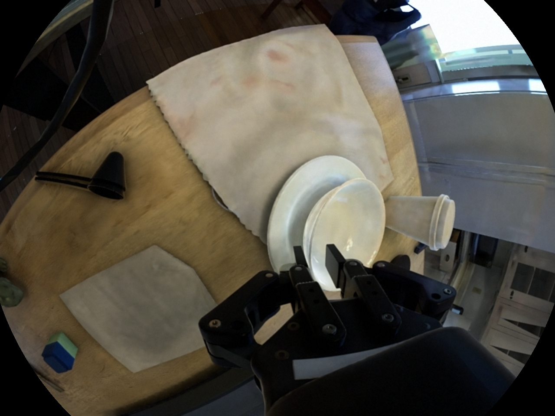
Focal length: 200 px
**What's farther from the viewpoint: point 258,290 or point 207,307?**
point 207,307

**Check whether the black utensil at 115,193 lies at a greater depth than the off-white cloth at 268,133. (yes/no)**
no

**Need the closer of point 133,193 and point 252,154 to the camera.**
point 133,193

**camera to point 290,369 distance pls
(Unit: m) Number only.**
0.052

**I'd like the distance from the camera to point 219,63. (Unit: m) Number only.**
0.160

